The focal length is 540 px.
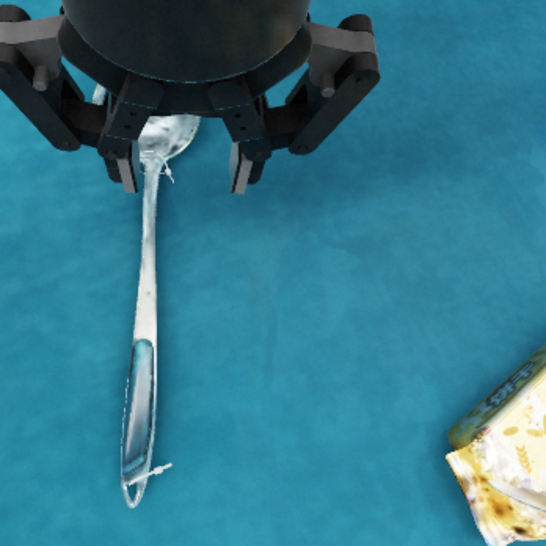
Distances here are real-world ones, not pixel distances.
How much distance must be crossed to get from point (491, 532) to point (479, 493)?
20 mm

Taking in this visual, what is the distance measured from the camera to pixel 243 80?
179mm

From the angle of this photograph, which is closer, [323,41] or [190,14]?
[190,14]

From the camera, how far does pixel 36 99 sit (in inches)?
7.18

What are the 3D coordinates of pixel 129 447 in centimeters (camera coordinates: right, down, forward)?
(-8.1, 9.6, 29.9)

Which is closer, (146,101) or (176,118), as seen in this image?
(146,101)

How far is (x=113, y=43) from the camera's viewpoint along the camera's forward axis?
0.131 meters

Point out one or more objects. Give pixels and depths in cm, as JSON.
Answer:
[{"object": "silver ladle", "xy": [157, 134], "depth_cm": 36.6}]

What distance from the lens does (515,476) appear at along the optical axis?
0.305 metres

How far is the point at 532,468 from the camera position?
0.308 metres

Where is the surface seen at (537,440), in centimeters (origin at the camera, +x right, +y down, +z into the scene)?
(13.8, 8.7, 31.4)

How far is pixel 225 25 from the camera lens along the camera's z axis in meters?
0.124

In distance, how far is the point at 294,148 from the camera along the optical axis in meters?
0.229

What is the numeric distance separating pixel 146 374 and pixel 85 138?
145 millimetres

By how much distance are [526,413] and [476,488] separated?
4.9cm

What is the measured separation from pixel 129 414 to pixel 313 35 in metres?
0.222

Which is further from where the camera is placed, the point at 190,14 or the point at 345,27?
the point at 345,27

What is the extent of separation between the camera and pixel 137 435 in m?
0.300
